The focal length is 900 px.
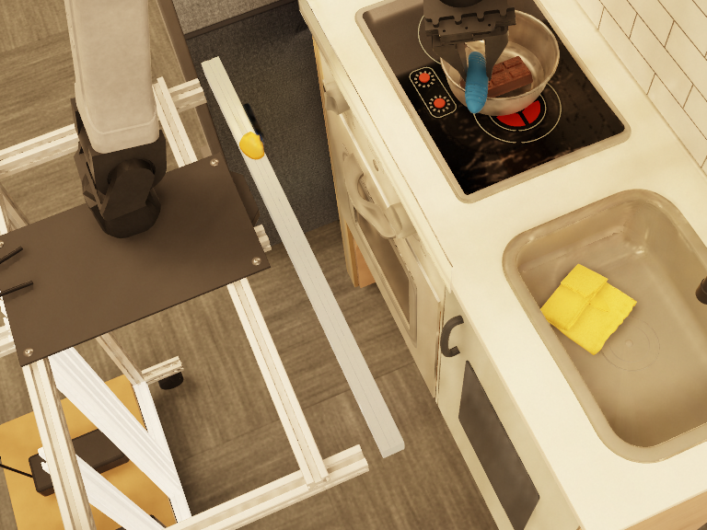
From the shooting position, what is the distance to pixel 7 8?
1983mm

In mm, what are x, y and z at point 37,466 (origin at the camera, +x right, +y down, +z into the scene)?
(-479, 306, 1369)

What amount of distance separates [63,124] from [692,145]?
1321 mm

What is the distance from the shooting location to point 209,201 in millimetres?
868

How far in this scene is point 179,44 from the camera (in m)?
1.202

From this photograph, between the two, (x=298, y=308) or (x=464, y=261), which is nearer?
(x=464, y=261)

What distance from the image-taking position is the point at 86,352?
5.209 ft

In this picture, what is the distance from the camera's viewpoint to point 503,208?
2.908ft

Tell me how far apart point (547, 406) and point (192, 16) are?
27.60 inches

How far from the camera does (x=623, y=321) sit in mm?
895

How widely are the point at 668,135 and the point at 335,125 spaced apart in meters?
0.417

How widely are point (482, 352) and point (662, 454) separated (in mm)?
194

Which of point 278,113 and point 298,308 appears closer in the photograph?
point 278,113

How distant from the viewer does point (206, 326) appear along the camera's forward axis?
1598 mm

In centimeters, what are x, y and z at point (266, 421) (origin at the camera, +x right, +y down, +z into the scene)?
(-14.5, 26.2, 150.9)

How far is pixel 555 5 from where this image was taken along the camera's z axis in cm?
100.3

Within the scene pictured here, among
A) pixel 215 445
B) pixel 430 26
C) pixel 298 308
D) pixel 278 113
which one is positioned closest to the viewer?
pixel 430 26
